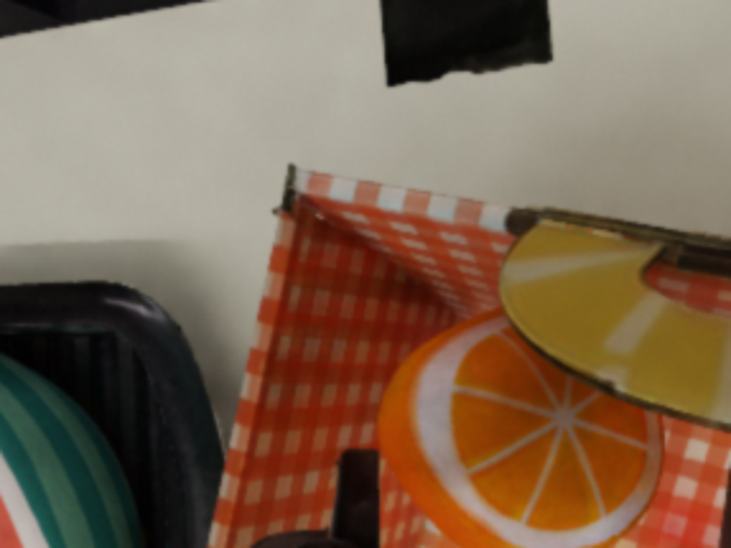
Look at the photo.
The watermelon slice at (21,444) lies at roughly 27.2 cm from the camera.
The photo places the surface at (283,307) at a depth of 18.7 cm.
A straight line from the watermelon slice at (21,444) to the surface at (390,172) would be 13.6 cm long.
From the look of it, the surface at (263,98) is 30.0 cm from the camera.
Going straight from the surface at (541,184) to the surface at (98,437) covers 16.1 cm.
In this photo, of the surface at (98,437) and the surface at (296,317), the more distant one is the surface at (98,437).
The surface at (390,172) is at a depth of 28.4 cm.
